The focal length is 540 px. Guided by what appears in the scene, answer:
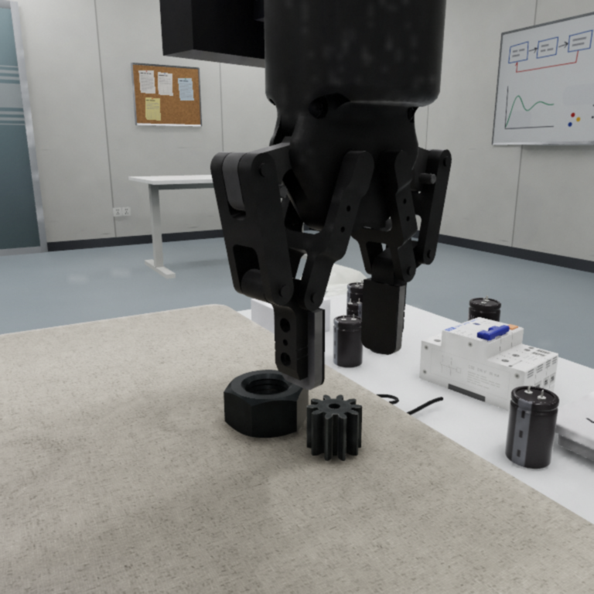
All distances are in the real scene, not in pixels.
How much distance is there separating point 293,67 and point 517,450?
0.291 meters

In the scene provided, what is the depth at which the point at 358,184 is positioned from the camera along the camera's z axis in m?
0.222

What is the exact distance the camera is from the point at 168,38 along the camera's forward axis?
0.814ft

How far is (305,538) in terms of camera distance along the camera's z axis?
233 mm

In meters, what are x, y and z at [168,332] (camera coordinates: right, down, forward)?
(-0.118, 0.032, 0.500)

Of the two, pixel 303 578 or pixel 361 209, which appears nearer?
pixel 303 578

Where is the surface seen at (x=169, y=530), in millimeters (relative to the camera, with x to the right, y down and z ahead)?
(-56, 102, 238)

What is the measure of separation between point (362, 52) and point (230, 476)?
0.206m

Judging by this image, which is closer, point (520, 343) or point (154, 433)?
point (154, 433)

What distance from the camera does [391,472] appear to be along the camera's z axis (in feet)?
0.920

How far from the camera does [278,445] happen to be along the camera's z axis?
30.7cm

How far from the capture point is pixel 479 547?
0.746ft

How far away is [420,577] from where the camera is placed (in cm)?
21.2

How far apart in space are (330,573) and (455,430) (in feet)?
0.759

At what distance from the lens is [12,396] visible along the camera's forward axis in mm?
369

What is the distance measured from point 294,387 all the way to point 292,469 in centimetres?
5.4

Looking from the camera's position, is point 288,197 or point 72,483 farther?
point 72,483

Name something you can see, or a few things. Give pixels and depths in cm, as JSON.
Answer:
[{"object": "black nut", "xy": [256, 406], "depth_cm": 30.7}, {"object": "white circuit breaker", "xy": [451, 364], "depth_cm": 48.2}, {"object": "black cylinder", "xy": [530, 434], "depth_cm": 35.9}, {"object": "small gear", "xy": [334, 423], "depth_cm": 28.9}]
